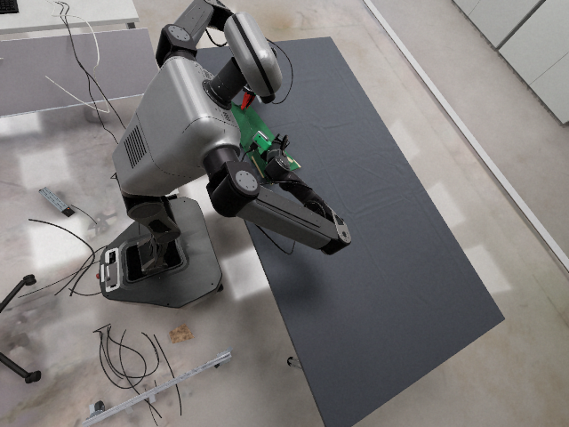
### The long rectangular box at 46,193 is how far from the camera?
186cm

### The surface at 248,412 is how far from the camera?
167cm

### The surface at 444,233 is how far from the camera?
131cm

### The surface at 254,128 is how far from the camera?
133cm

